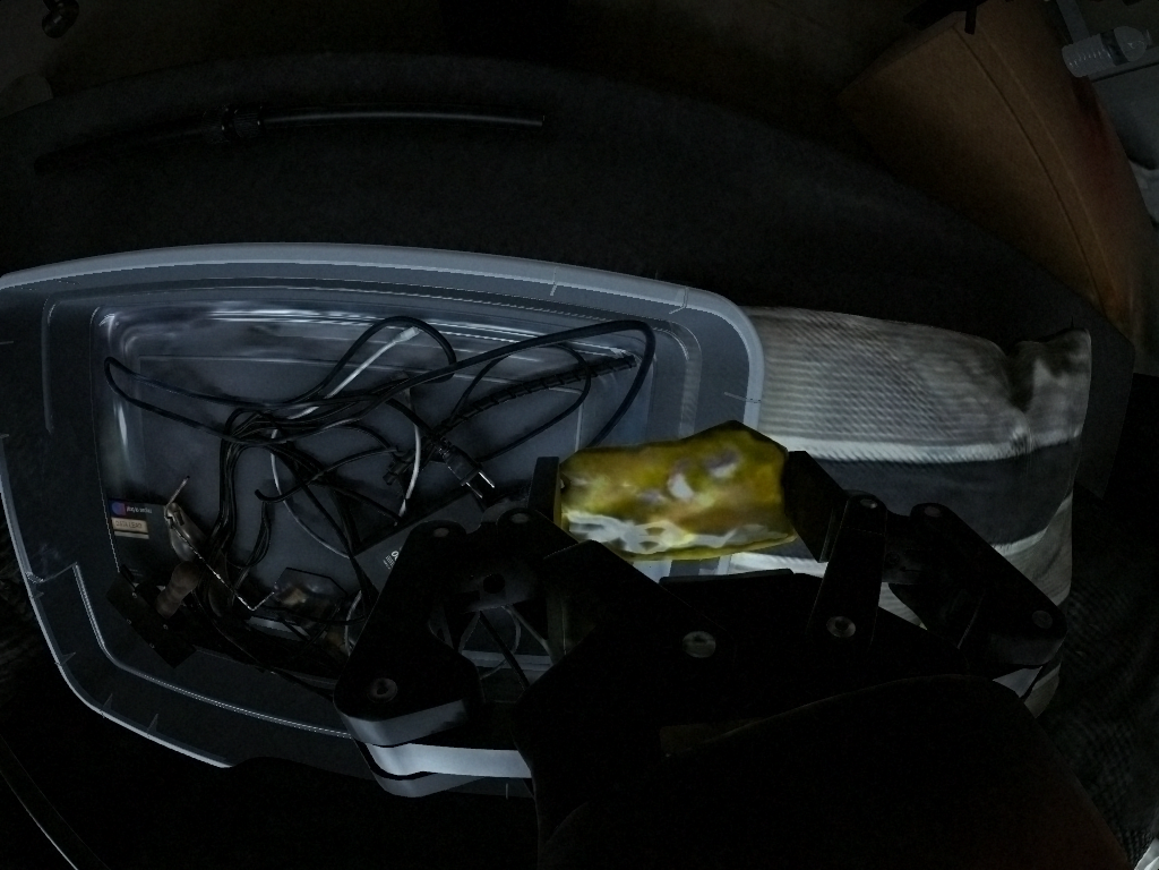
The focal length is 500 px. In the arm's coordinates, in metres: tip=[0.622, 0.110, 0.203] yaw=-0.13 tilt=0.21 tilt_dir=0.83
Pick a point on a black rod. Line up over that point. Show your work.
Black rod: at (233, 118)
Spot straight below the gripper: (588, 394)
Error right in the image ≈ -0.282 m
Error up in the image ≈ 0.239 m
Image right, in the arm's axes = (cos(yaw), sin(yaw)) = (cos(-0.13), sin(-0.13)) = (0.992, -0.130)
Image up, in the arm's axes = (-sin(yaw), cos(yaw)) = (0.130, 0.992)
Move = error right × image right + error up × image up = -0.282 × (0.992, -0.130) + 0.239 × (0.130, 0.992) = (-0.249, 0.274) m
Target = tip + move = (0.622, 0.110) + (-0.249, 0.274) = (0.373, 0.384) m
Distance to move = √((-0.249)² + 0.274²) = 0.370 m
Lined up to begin with (within 0.02 m)? 0.370 ≥ 0.02, so no
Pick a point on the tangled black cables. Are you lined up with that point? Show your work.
Tangled black cables: at (370, 569)
Spot straight below the gripper: (588, 394)
Error right in the image ≈ -0.176 m
Error up in the image ≈ -0.126 m
Image right, in the arm's axes = (cos(yaw), sin(yaw)) = (cos(-0.13), sin(-0.13)) = (0.992, -0.130)
Image up, in the arm's axes = (-sin(yaw), cos(yaw)) = (0.130, 0.992)
Move = error right × image right + error up × image up = -0.176 × (0.992, -0.130) + (-0.126) × (0.130, 0.992) = (-0.191, -0.102) m
Target = tip + move = (0.622, 0.110) + (-0.191, -0.102) = (0.431, 0.008) m
Distance to move = √((-0.191)² + (-0.102)²) = 0.217 m
Lined up (within 0.02 m)? 0.217 ≥ 0.02, so no
